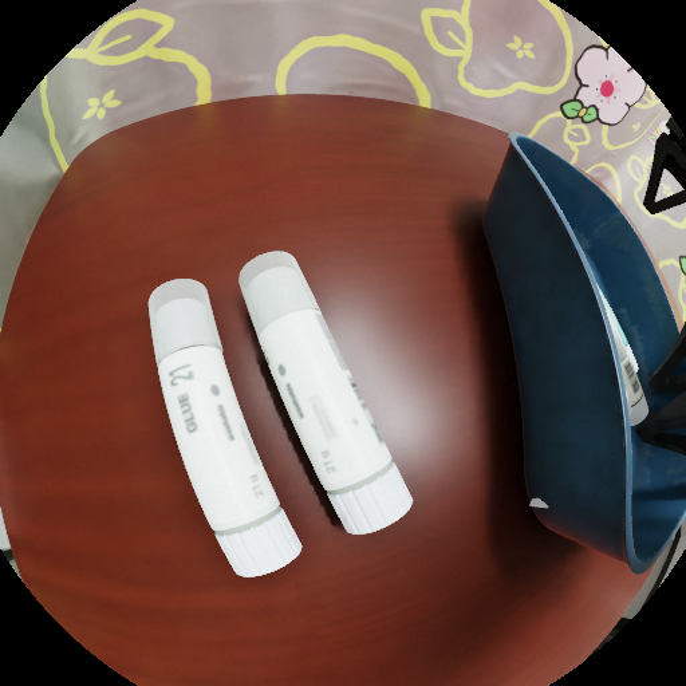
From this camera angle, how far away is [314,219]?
0.429 feet

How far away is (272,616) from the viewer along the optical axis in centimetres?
6.4

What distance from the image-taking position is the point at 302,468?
89 mm

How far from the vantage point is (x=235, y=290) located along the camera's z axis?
109 millimetres

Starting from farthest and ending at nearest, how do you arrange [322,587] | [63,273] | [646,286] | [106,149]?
1. [106,149]
2. [646,286]
3. [63,273]
4. [322,587]

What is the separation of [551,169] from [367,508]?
23.0cm

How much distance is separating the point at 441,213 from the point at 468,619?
222mm

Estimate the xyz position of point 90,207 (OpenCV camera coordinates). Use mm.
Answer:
(-171, -92, 113)

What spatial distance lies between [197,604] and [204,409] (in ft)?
0.274

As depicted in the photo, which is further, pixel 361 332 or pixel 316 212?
pixel 316 212

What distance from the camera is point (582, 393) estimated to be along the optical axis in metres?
0.069

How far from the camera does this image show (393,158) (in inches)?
6.60

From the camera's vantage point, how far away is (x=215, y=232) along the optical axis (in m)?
0.119

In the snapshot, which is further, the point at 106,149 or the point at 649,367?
the point at 106,149

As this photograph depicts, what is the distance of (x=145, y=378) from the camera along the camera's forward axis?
0.089 metres

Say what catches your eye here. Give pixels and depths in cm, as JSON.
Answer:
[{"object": "white glue stick", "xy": [233, 480], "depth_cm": 6.4}]

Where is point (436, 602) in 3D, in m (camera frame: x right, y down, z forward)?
(0.039, 0.108, 0.074)

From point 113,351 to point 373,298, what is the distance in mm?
118
